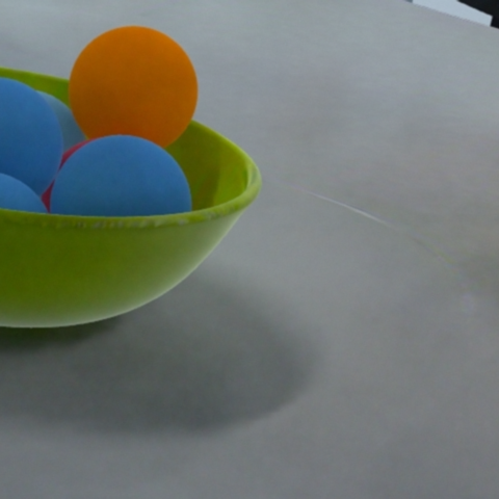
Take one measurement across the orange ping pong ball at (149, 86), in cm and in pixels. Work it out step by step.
Physical size ≈ 3.9 cm
Edge pixels: (69, 76), (197, 93)
Size in the image = √((197 - 69)² + (93 - 76)²) = 129 px
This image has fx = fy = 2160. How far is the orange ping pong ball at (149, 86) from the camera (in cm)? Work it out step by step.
Depth = focal length · physical size / size in the image = 2160 · 3.9 / 129 = 65.3 cm
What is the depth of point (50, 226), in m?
0.558
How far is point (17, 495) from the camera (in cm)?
51.9
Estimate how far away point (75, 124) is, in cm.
65.9
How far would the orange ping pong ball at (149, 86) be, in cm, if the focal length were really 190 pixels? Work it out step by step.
Depth = focal length · physical size / size in the image = 190 · 3.9 / 129 = 5.7 cm
